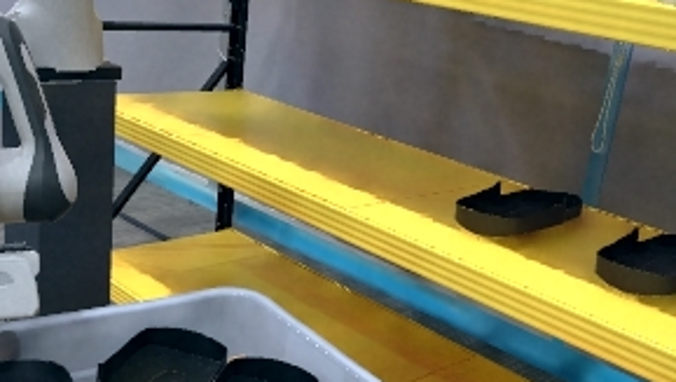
Pixel column 66, row 219 and pixel column 214, row 106: which one is nearer to the camera?
A. pixel column 214, row 106 B. pixel column 66, row 219
B. pixel column 66, row 219
What depth would a depth sensor at the camera report for pixel column 515, row 237?
A. 1.46 metres B. 8.52 metres C. 4.73 metres D. 2.63 metres
A. 1.46 metres
Order pixel column 628, row 366 and pixel column 83, row 195 by distance to the camera: which is closest?
A. pixel column 628, row 366 B. pixel column 83, row 195
A. pixel column 628, row 366
Compute the depth of pixel column 38, row 167 in camera coordinates.
A. 0.19 metres B. 1.10 metres C. 0.35 metres D. 0.62 metres
B. 1.10 metres
Where along the depth axis is pixel column 85, row 298, counting from the camera?
A. 2.49 metres B. 3.83 metres C. 1.62 metres
C. 1.62 metres
